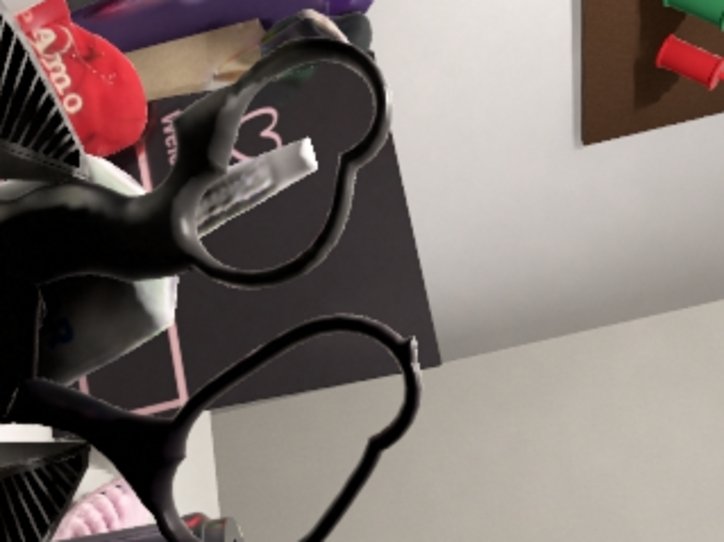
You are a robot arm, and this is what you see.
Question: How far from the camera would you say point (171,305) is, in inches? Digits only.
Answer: 8.0

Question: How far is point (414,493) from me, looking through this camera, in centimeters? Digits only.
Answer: 144.3

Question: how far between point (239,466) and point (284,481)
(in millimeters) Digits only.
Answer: 79

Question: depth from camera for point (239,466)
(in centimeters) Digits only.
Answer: 152.2

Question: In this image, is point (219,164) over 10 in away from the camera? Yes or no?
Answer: no

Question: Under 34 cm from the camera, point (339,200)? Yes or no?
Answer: yes

